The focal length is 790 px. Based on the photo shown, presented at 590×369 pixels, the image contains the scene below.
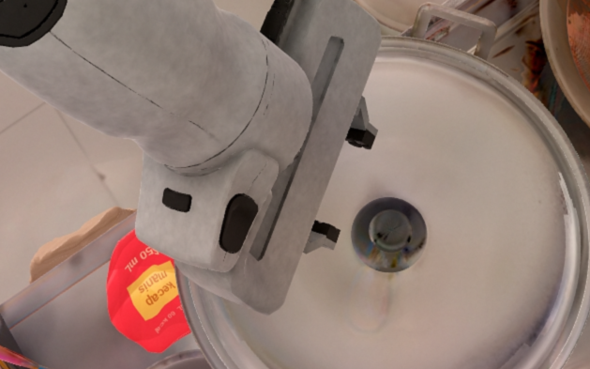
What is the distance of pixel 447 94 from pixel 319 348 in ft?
0.762

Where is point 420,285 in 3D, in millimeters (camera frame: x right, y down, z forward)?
(99, 80, 625)

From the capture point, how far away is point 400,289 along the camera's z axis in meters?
0.625

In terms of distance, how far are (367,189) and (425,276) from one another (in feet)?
0.273

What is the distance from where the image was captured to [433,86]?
65.7 cm

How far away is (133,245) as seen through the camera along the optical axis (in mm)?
1017

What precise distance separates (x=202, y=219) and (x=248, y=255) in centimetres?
5.0

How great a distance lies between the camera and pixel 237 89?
0.384 m

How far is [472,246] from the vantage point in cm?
63.0

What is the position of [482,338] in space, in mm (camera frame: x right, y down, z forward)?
(146, 120, 615)

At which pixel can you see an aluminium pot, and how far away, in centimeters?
(560, 136), 68.4 centimeters

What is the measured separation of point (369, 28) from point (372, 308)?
23.3 centimetres

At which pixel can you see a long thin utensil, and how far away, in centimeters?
[20, 361], 82.5 centimeters

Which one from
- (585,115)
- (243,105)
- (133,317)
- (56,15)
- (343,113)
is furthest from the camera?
(133,317)

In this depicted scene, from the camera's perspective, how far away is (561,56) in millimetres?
832

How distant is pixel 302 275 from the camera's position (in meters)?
0.634

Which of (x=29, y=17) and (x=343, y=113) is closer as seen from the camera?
(x=29, y=17)

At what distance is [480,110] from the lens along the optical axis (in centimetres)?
65.1

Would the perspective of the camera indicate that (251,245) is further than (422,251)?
No
